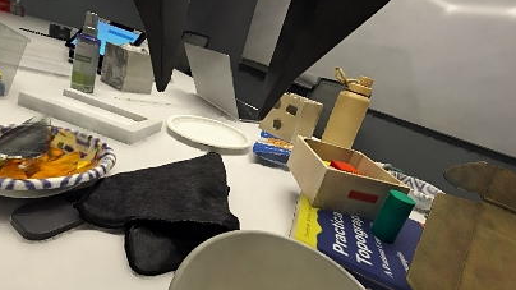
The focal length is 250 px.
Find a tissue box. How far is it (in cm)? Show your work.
Pixel: (127, 73)
Endpoints: (123, 91), (132, 49)
Size in the image = sqrt((132 - 123)^2 + (91 - 49)^2) = 43 px
True size ≈ 12.8 cm
Depth = focal length * true size / size in the image = 250 * 12.8 / 43 = 74.4 cm
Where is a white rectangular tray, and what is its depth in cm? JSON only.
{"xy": [130, 120], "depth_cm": 51.6}
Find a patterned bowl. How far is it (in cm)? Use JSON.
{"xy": [93, 151], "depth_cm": 32.8}
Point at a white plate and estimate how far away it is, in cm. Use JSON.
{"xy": [212, 133], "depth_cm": 63.1}
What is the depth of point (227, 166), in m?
0.47
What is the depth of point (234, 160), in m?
0.51
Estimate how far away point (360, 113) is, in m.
0.69
